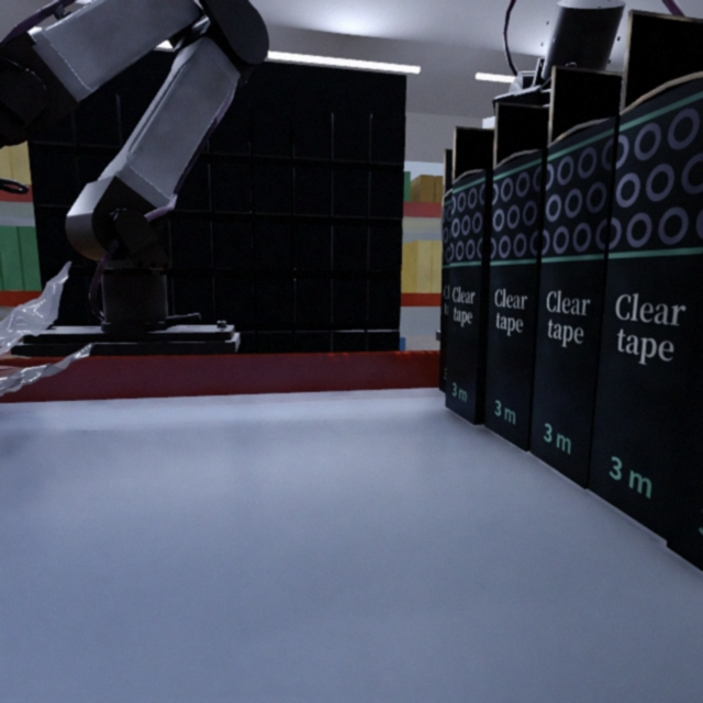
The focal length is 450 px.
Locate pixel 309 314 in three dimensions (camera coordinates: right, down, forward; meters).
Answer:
(-0.145, -0.126, 1.550)

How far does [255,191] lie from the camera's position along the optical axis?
145.5 cm

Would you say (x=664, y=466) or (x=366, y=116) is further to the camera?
(x=366, y=116)

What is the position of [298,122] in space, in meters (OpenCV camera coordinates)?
(-0.171, -0.733, 1.446)

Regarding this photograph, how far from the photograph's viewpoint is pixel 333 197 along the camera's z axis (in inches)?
59.18

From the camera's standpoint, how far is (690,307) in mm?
115

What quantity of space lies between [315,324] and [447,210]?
133.6 cm

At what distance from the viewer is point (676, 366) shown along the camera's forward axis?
120 millimetres

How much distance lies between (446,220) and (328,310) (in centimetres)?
129.6

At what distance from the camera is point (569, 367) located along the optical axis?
16.1 cm

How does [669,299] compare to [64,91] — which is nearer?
[669,299]

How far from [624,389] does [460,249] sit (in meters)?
0.12

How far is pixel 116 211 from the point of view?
42.2cm

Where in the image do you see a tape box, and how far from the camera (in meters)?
(515,216), 0.189 meters

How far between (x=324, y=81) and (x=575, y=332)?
5.212 feet

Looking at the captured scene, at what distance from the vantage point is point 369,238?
1.55 meters

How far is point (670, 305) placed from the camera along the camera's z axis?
0.397ft
